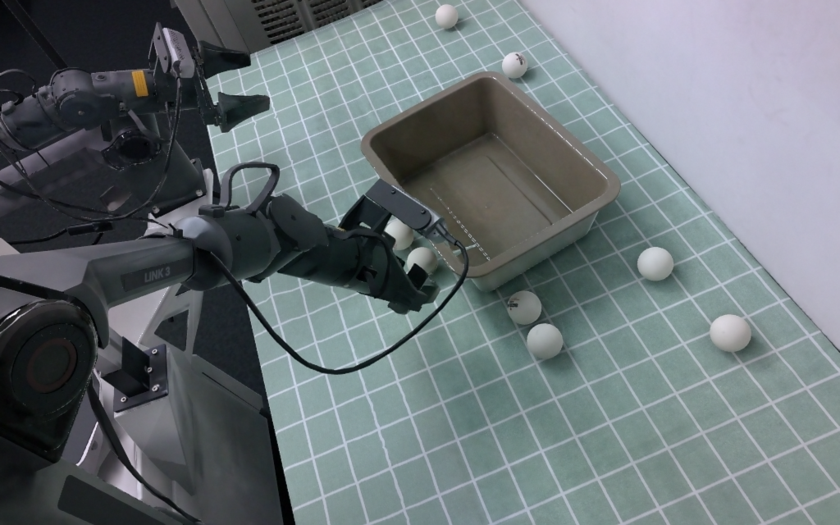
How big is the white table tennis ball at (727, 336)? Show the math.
Real size ≈ 4.0 cm
Endpoints: (721, 350), (738, 316)
Size in the image = √((738 − 721)² + (350 − 316)²) = 38 px
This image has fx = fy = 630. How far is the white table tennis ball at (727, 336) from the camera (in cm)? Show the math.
Depth = focal length × real size / size in the image = 630 × 4.0 / 38 = 66.3 cm
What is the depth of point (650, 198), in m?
0.835
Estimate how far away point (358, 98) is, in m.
1.077
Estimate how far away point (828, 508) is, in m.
0.591
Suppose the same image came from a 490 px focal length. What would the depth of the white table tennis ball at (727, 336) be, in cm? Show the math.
Depth = focal length × real size / size in the image = 490 × 4.0 / 38 = 51.6 cm
